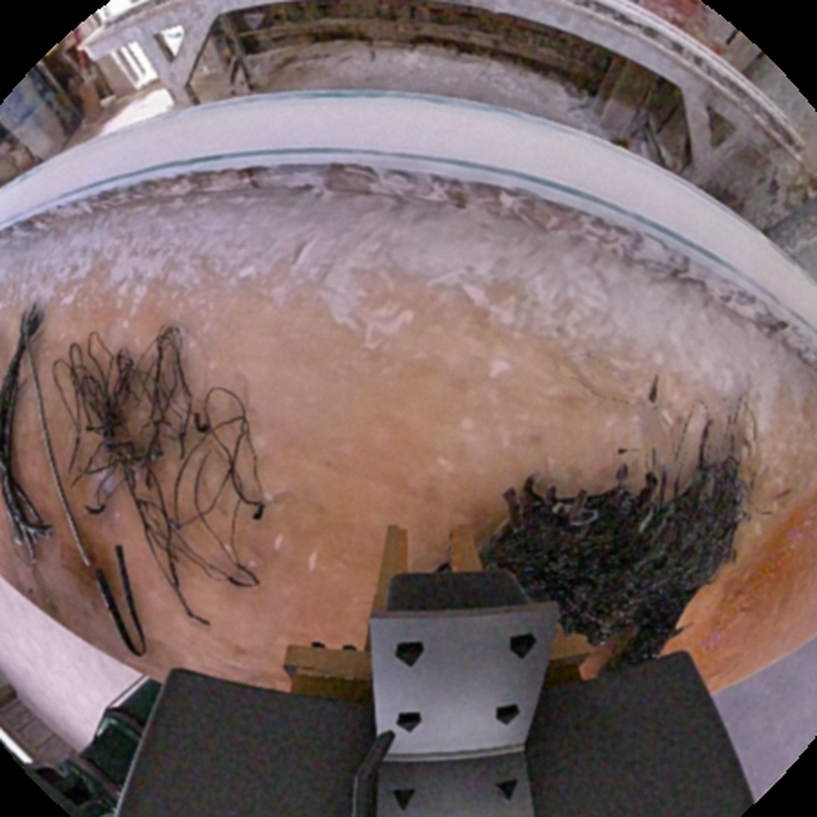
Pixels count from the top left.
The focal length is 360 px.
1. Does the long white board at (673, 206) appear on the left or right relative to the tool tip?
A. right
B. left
A
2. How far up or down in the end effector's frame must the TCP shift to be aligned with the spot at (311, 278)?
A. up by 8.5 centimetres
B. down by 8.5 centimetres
A
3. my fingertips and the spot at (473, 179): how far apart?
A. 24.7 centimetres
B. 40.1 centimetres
A
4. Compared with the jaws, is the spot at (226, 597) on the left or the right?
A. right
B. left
B
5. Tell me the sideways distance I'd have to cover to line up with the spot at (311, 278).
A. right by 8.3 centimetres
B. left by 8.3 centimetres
B
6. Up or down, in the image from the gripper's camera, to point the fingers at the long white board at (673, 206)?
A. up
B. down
A
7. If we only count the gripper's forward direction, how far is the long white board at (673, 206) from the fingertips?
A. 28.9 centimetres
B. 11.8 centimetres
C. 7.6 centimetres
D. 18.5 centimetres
D
